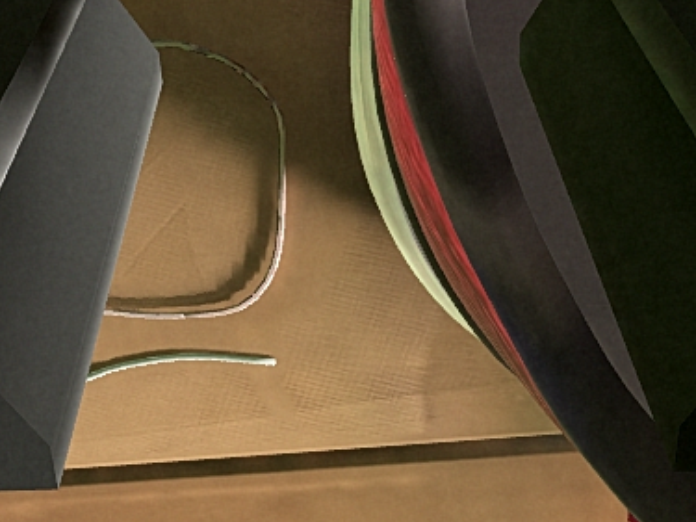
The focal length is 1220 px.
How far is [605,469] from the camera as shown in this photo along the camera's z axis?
0.418 feet

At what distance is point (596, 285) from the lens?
8.36 inches

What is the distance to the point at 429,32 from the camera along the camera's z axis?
140mm

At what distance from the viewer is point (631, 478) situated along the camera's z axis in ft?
0.408

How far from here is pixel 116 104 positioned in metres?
0.094

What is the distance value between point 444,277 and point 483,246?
34mm

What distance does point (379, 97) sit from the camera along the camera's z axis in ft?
0.568

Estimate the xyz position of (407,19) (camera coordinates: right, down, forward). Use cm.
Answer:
(0.7, -2.8, 14.0)

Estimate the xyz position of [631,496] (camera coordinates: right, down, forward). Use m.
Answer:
(0.028, 0.023, 0.125)

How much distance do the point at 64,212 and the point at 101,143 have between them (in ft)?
0.038

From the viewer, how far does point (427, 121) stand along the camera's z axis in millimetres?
143

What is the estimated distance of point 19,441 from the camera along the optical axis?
63 millimetres

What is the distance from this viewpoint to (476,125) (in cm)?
14.1

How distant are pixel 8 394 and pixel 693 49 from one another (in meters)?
0.038

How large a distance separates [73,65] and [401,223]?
116mm

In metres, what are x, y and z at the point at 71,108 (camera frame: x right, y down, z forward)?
(-0.020, -0.011, 0.086)

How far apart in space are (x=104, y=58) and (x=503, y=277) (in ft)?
0.195
